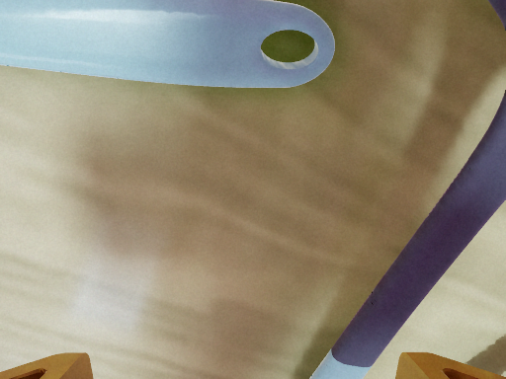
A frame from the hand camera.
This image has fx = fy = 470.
Q1. Find the depth of the spot at pixel (100,32).
A1. 0.114 meters

Q2. From the tips of the fingers, how far is it to the spot at pixel (317,69)?
A2. 0.077 meters

Q3. left/right + up/down from the tool axis to the spot at pixel (100,32)
A3. left 0.034 meters and up 0.058 meters

Q4. Are the gripper fingertips closer than 0.04 meters to the spot at pixel (307,19)? (yes/no)
A4. no

